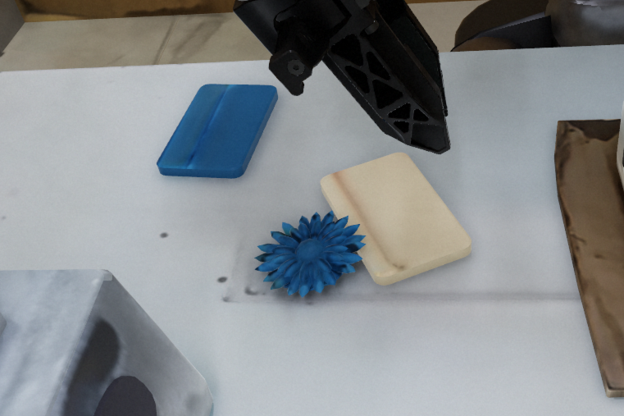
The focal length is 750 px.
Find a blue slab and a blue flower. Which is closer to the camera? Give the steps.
Blue slab: at (231, 114), depth ≈ 48.5 cm
Blue flower: at (318, 240), depth ≈ 38.9 cm
Compare the depths: 38.9 < 48.5
Closer: blue flower
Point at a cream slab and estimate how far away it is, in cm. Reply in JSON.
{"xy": [405, 230], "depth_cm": 39.7}
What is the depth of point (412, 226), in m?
0.399
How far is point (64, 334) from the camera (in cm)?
26.8
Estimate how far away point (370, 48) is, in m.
0.280
